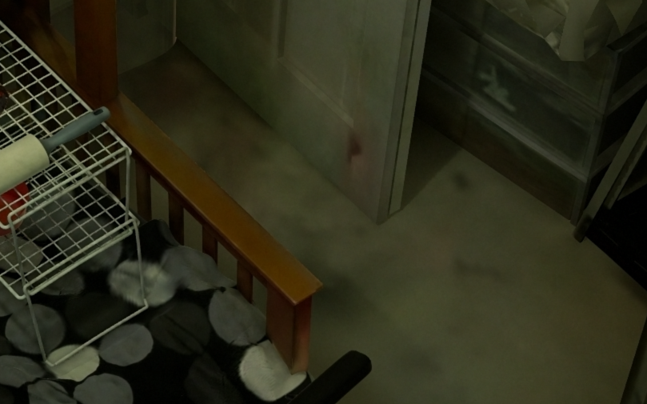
The spot at 89,396 vs the spot at 329,204, which is nearer the lens? Use a full sentence. Looking at the spot at 89,396 and the spot at 329,204, the camera sits closer to the spot at 89,396.
Next, the distance between the spot at 329,204 and the polka dot duvet at 183,266. [feet] Roughly is fine. Use a full sentence. The distance of the spot at 329,204 from the polka dot duvet at 183,266 is about 4ft.
What's the 3D distance the spot at 545,38 to the spot at 89,396? [feet] Roughly is fine. Tell me briefly. The spot at 545,38 and the spot at 89,396 are 5ft apart.
Give me the depth of the spot at 421,354. [feet] Roughly is fine. Tell me briefly. The spot at 421,354 is at a depth of 14ft.
From the camera, how far is the white lint roller at 10,162? [feet] Roughly is fine. Use a full sentence. Looking through the camera, the white lint roller at 10,162 is about 10ft away.
does the polka dot duvet at 183,266 sit further than 20ft away from the lens nope
